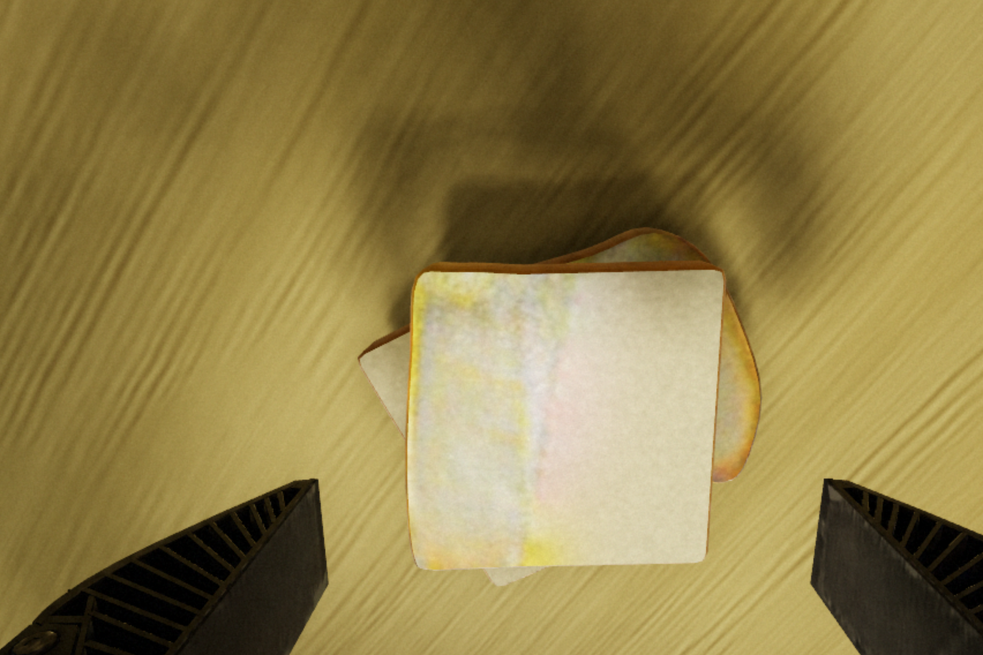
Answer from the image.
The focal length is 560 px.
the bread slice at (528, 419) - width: 9.1 cm
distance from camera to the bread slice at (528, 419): 16.3 cm
